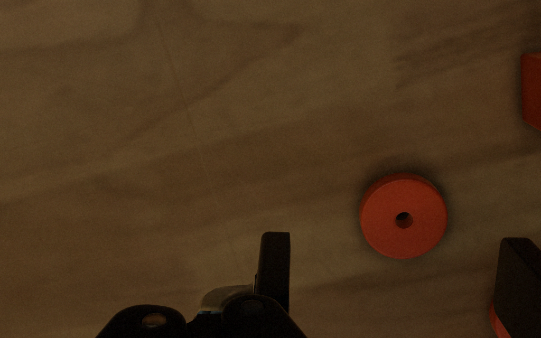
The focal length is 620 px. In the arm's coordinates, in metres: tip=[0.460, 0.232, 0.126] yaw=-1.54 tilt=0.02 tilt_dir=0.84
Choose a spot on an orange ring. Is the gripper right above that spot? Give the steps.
Orange ring: at (379, 231)
Going straight down, the gripper lands at: (355, 159)
Gap right in the image ≈ 0.010 m
Gap up in the image ≈ -0.028 m
Image right, in the arm's axes = (cos(yaw), sin(yaw)) = (cos(-1.54), sin(-1.54)) = (0.031, -1.000)
Image up, in the arm's axes = (-sin(yaw), cos(yaw)) = (1.000, 0.031)
Move = gap right · image right + gap up · image up = 0.010 · (0.031, -1.000) + (-0.028) · (1.000, 0.031) = (-0.028, -0.011) m
New position = tip + move = (0.460, 0.232) + (-0.028, -0.011) = (0.432, 0.221) m
Length of the move = √((-0.028)² + (-0.011)²) = 0.030 m
Lined up (within 0.02 m)? 0.030 ≥ 0.02, so no
